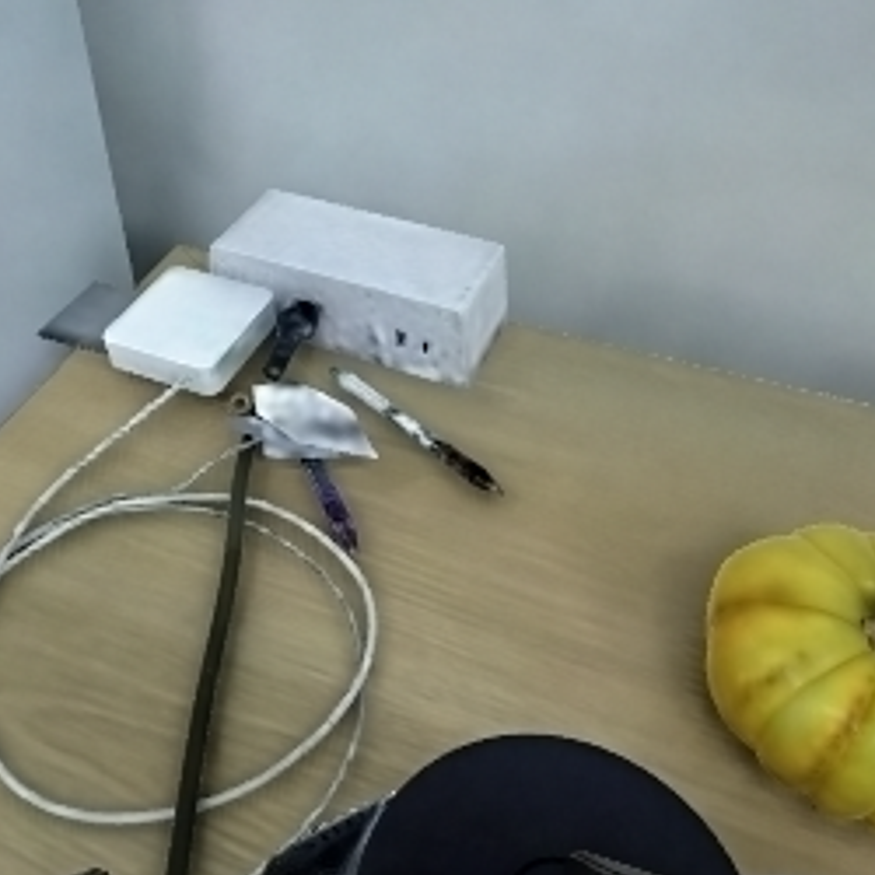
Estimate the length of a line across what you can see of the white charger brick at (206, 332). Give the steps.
Actual size ≈ 8.5 cm
Opposite edges: (126, 309), (255, 347)
Size in pixels = √((255 - 126)² + (347 - 309)²) = 134 px
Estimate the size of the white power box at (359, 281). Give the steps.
Actual size ≈ 19.2 cm
Opposite edges: (217, 241), (507, 324)
Size in pixels = √((507 - 217)² + (324 - 241)²) = 302 px
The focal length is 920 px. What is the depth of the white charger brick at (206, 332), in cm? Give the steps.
Distance from the camera = focal length · actual size / size in pixels = 920 · 8.5 / 134 = 58.4 cm
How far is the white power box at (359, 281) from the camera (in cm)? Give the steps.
Distance from the camera = focal length · actual size / size in pixels = 920 · 19.2 / 302 = 58.5 cm
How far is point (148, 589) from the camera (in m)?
0.457
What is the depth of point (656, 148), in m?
0.596
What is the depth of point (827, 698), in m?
0.346
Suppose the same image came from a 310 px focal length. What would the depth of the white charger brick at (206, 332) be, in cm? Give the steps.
Distance from the camera = focal length · actual size / size in pixels = 310 · 8.5 / 134 = 19.7 cm
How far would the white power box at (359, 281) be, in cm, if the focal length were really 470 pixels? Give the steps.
Distance from the camera = focal length · actual size / size in pixels = 470 · 19.2 / 302 = 29.9 cm
